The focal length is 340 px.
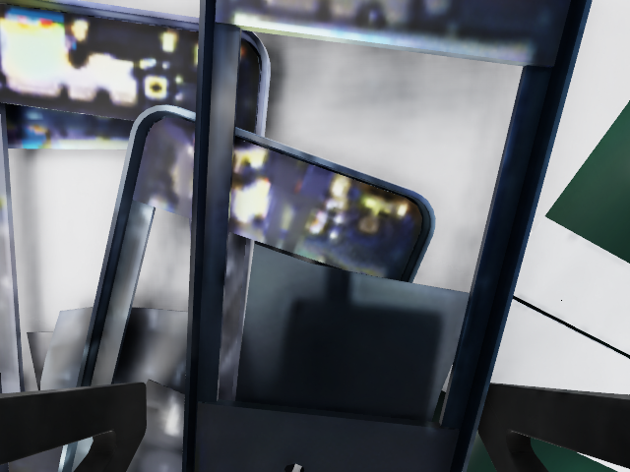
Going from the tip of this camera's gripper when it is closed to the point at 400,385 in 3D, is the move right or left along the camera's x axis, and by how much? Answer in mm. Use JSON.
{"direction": "right", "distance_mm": 24}

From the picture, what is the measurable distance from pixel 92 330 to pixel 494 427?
108 millimetres

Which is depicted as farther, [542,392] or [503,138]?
[503,138]

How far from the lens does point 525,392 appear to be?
75mm

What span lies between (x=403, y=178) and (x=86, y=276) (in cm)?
10.5

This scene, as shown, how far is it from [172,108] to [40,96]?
0.130 ft

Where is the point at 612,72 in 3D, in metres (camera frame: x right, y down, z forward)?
(0.081, -0.045, 0.094)

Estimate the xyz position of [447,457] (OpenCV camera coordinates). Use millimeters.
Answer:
(37, 63, 97)

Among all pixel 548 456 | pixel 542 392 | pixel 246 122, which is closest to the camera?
pixel 542 392

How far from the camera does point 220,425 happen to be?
0.10 metres

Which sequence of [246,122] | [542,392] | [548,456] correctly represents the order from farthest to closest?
[548,456], [246,122], [542,392]

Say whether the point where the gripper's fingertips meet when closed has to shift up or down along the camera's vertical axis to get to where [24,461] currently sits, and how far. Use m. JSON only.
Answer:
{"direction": "down", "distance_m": 0.028}

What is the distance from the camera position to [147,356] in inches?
4.30

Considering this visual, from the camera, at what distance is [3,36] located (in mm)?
86

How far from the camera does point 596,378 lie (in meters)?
0.12

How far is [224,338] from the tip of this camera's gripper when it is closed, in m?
0.03

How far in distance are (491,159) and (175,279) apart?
0.341ft

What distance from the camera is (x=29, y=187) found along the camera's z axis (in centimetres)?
10.5

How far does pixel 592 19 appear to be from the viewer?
0.09 metres

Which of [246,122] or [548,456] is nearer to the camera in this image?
[246,122]

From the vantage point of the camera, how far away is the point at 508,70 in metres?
0.10

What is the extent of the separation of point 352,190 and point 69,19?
3.21 inches

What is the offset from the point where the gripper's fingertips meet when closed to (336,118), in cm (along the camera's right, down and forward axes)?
(0.7, -8.2, 0.3)

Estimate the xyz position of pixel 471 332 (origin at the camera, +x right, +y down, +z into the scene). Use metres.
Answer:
(0.040, 0.025, 0.089)

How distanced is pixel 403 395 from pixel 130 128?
10.7 cm

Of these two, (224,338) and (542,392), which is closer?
(542,392)

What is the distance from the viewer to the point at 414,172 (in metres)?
0.10
